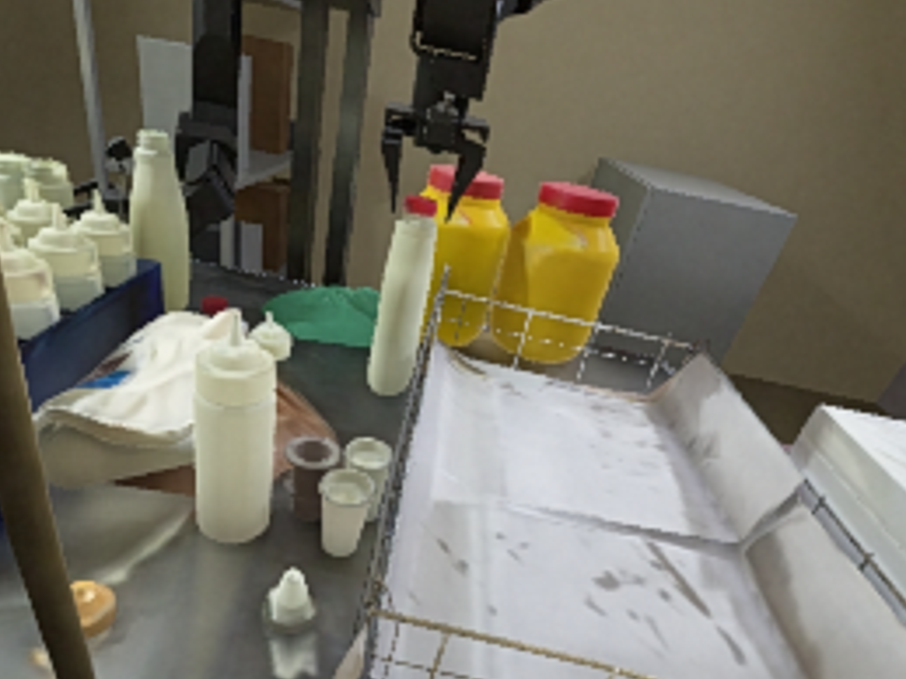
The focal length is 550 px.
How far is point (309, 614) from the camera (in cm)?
39.7
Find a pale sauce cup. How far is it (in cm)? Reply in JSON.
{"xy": [344, 530], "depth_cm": 43.8}
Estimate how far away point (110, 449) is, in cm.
43.8
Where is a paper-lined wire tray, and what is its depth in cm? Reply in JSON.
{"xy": [515, 505], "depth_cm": 53.2}
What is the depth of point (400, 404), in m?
0.684
